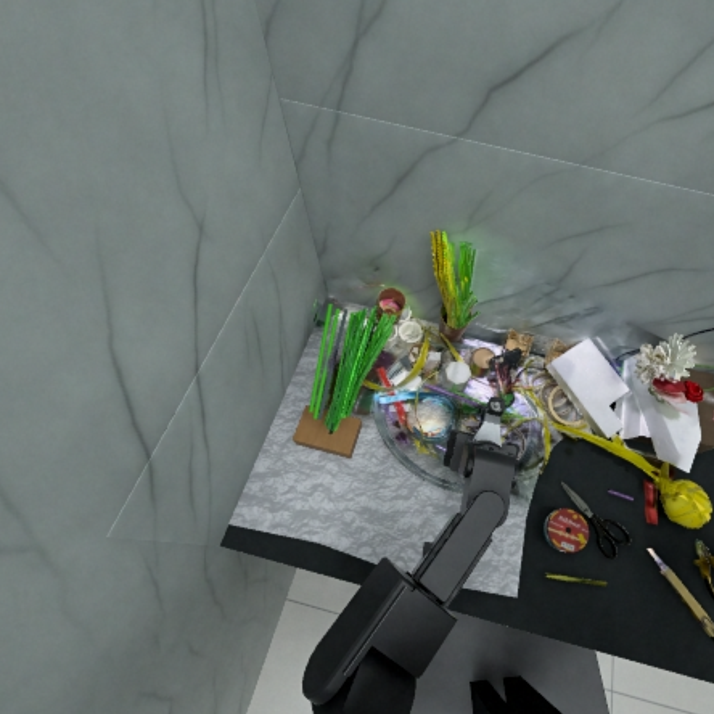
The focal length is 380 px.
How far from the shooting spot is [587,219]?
55.8 centimetres

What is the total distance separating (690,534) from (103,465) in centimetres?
98.1

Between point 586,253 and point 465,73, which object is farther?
point 586,253

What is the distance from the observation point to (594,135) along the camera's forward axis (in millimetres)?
472

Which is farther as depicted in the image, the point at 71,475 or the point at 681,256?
the point at 681,256

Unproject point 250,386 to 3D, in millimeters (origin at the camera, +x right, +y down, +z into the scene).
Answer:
(-171, 65, 703)

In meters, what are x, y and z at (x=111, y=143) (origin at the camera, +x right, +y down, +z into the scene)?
(-0.197, -0.174, 0.387)

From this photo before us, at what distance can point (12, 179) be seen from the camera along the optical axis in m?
0.32

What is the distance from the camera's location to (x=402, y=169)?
0.62 m

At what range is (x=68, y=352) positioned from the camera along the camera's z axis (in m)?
0.38

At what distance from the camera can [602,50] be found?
40.9 cm

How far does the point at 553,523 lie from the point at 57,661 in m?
0.72

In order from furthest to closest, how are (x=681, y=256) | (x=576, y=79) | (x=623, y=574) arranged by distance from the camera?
(x=623, y=574), (x=681, y=256), (x=576, y=79)

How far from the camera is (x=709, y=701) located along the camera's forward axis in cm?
92.8

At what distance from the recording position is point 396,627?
0.39 meters

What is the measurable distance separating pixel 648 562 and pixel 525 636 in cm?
52.6

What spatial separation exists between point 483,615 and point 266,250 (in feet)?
2.41
